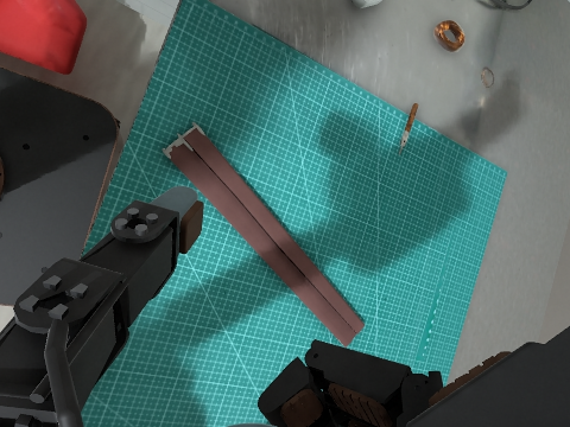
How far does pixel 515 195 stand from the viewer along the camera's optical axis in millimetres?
494

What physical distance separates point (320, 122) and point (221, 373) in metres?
0.27

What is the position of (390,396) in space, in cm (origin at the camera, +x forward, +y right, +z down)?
(12.9, 3.9, 6.7)

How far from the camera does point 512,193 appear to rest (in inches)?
19.33

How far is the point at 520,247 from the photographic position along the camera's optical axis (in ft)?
1.65

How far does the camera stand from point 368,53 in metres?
0.39

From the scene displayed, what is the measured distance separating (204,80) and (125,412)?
0.996ft

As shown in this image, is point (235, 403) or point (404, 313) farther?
point (404, 313)

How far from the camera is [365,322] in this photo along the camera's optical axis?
407 mm

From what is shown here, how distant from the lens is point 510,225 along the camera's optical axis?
0.49 metres

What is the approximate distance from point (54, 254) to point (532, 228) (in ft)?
2.96

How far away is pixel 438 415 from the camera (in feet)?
0.22

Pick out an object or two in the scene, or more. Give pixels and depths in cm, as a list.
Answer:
- copper ring (442, 27): 41.4 cm
- reddish-brown strip (278, 249): 35.9 cm

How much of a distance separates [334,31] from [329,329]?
0.32m

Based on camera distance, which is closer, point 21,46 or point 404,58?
point 404,58

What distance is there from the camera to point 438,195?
17.24 inches

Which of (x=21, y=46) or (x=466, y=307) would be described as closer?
(x=466, y=307)

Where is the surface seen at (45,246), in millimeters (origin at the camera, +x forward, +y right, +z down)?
(782, -505, 69)
